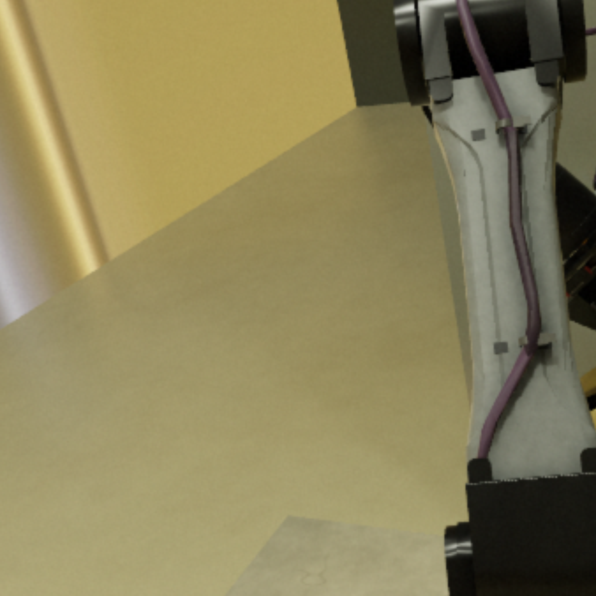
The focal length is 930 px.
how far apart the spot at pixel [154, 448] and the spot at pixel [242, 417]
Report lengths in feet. 0.8
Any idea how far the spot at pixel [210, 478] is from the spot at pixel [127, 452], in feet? 1.0
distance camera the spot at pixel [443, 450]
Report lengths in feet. 7.0
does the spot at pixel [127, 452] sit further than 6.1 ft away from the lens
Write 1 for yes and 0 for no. 1
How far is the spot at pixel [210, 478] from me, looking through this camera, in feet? 7.4
